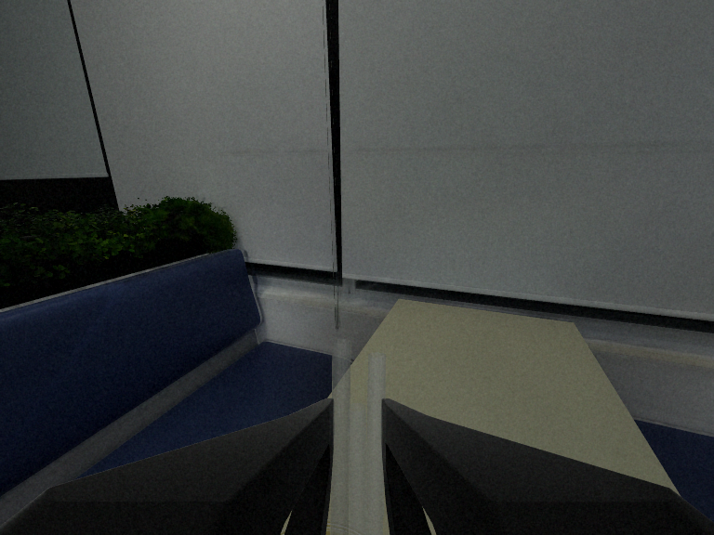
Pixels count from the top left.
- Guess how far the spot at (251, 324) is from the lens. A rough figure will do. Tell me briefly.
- Approximately 144 cm.
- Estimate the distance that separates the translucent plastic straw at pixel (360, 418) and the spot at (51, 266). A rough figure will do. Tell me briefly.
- ~123 cm
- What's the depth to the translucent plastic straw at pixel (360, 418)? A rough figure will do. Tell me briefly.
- 9 cm.
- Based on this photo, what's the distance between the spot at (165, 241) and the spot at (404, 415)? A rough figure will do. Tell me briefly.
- I get 141 cm.
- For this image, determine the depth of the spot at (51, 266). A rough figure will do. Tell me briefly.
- Roughly 91 cm.
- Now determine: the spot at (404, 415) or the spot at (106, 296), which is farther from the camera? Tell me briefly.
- The spot at (106, 296) is deeper.
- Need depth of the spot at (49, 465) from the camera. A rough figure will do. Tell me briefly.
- About 83 cm from the camera.
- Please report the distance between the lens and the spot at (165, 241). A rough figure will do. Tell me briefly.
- 123 cm or so.
